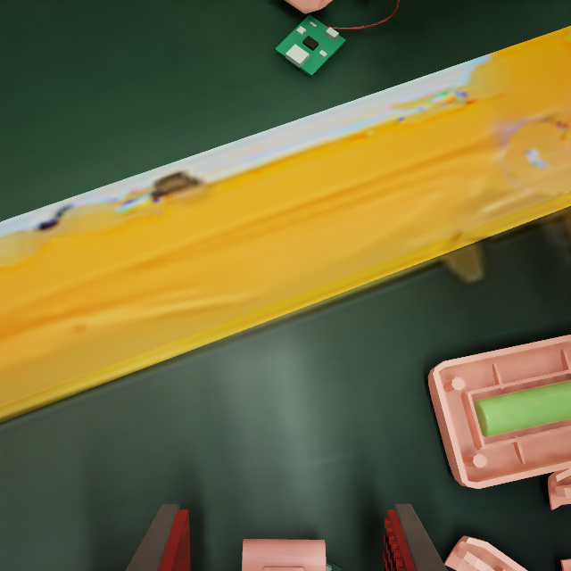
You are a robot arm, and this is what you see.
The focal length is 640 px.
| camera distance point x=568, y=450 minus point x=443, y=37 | -5.0 centimeters |
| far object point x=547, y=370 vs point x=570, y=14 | Point x=570, y=14 |
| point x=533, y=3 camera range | 29.6 centimeters |
